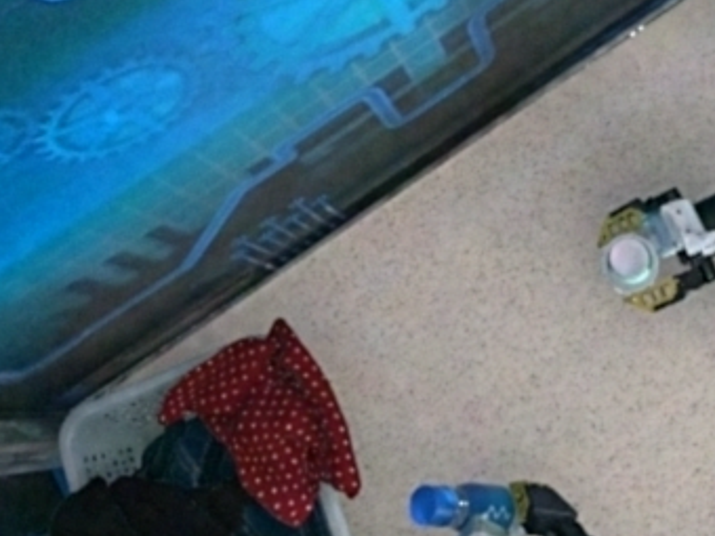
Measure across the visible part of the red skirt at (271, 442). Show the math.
True size ≈ 18.7 cm
Edge pixels: (212, 355), (313, 505)
Size in pixels = sqrt((313 - 212)^2 + (505 - 355)^2) = 181 px
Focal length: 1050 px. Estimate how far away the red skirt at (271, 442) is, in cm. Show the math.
Distance = focal length * true size / size in pixels = 1050 * 18.7 / 181 = 108.5 cm
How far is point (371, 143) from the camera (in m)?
1.113
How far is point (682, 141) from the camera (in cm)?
121.7
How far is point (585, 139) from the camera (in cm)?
123.1
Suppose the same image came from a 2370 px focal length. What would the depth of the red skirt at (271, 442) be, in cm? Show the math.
Distance = focal length * true size / size in pixels = 2370 * 18.7 / 181 = 244.9 cm
